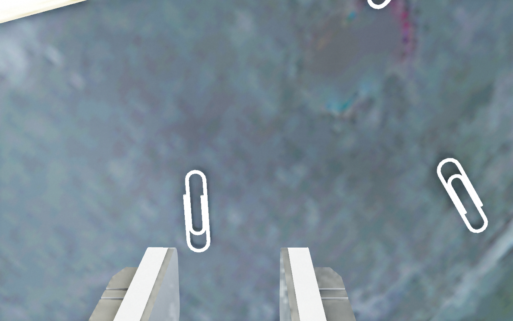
Q1. How much more forward travel do the fingers need to be level with the paperclip at (204, 203), in inches? Roughly is fine. Digits only.
A1. 2

Q2. How much more forward travel do the fingers need to be level with point (23, 257), in inches? Roughly is fine. Digits only.
A2. 2

Q3. How much more forward travel do the fingers need to be level with point (319, 176), in inches? Roughly is fine. Digits only.
A3. 2

